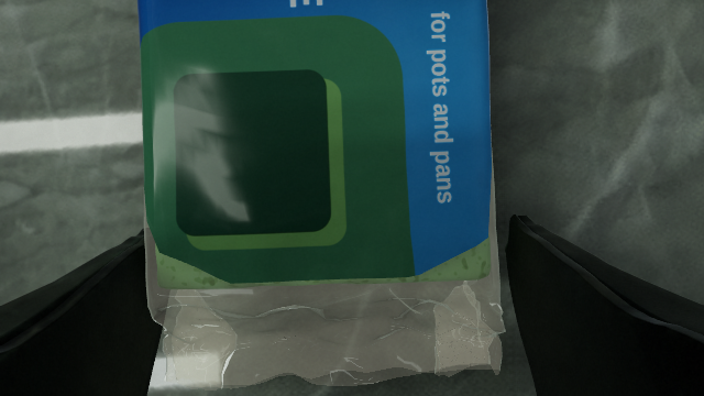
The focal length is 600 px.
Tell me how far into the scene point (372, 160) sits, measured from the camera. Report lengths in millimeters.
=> It's roughly 124 millimeters from the lens.
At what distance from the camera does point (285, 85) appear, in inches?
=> Around 4.9 inches.
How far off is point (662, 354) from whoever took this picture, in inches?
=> It's about 3.1 inches away.
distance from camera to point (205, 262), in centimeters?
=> Looks like 12.4 centimeters.
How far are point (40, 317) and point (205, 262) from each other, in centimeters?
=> I get 3.6 centimeters.
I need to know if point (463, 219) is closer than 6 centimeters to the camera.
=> No
